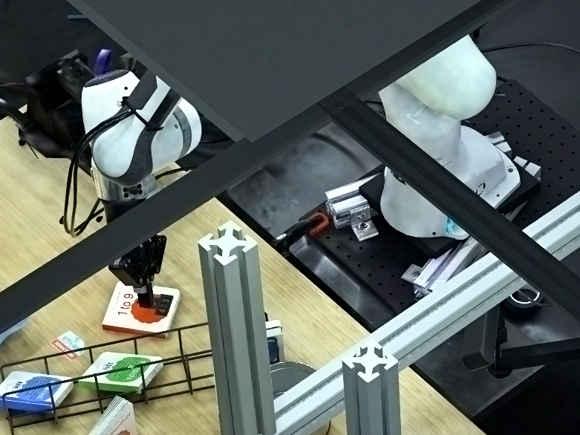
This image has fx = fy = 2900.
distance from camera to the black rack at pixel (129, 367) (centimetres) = 417
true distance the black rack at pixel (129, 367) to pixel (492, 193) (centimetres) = 67
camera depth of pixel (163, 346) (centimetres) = 434
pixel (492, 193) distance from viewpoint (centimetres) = 446
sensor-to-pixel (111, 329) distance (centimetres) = 436
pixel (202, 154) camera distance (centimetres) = 564
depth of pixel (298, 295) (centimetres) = 439
